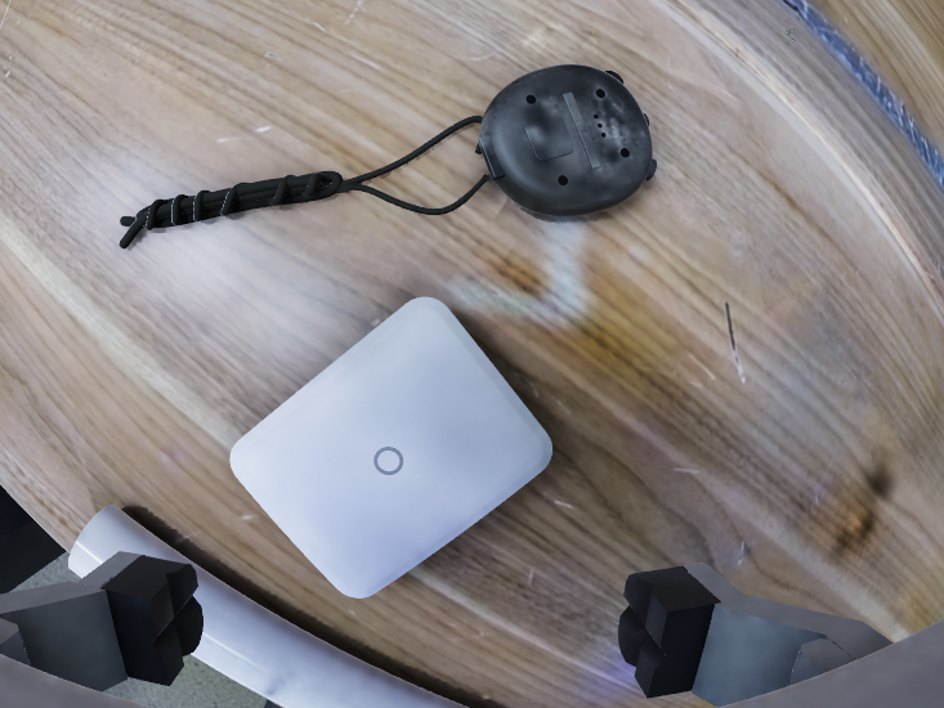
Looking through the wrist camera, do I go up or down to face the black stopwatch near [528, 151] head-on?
In the picture, up.
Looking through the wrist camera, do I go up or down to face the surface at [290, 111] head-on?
In the picture, up.
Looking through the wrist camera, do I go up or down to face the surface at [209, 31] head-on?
In the picture, up.
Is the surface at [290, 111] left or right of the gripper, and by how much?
Estimate: 5.4 cm to the left.
